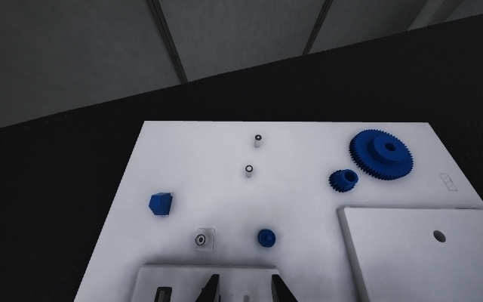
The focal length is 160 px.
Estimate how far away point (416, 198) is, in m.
0.161
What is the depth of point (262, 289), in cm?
12.2
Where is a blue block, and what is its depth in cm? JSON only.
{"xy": [163, 203], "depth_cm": 14.3}
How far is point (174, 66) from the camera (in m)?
0.928
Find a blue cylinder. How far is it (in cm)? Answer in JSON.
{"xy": [263, 239], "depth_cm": 13.3}
